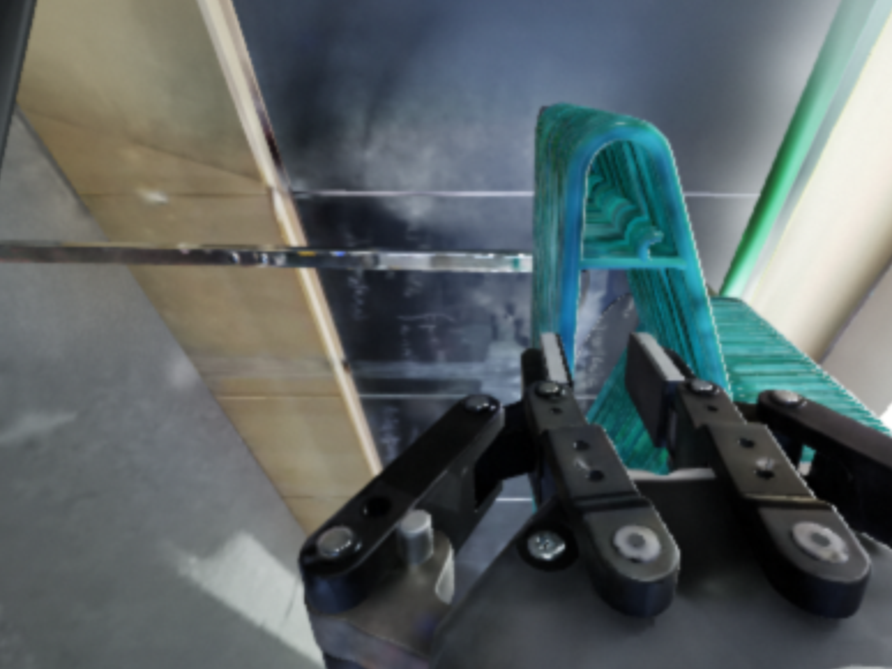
How big is the sideways gap from the hand to the teal hanger at x=667, y=183, and which way, in mm? Return JSON. Use signs: + is right. -> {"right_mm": 42}
How much up-down offset separates the teal hanger at x=667, y=183 from the TCP's approach line in the tool frame, in mm? Return JSON. Positive means up. -> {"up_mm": 53}
How far ahead along the tool axis is the teal hanger at x=667, y=183 from the TCP, in mm? Return JSON. -> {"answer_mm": 65}
Looking at the image, how far left or right of the fingertips is point x=607, y=241, in mm? Return JSON. Count right as positive. -> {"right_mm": 26}
